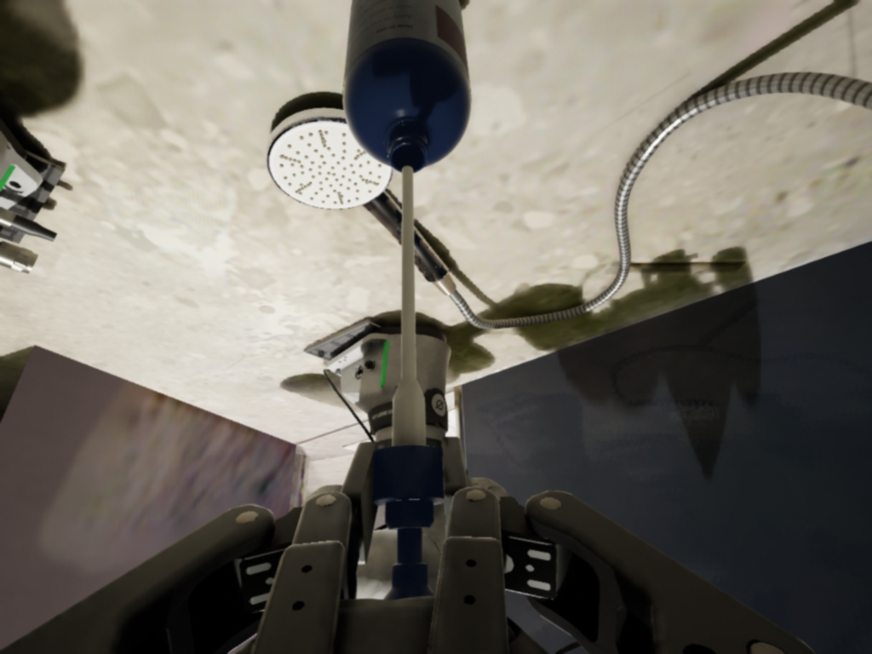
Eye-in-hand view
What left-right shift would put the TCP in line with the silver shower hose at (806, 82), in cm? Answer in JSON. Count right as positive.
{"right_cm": 27.3}
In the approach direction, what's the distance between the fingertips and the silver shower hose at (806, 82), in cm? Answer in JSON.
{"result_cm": 18.4}
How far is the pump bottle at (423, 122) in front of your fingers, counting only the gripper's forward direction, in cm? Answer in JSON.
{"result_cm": 9.2}
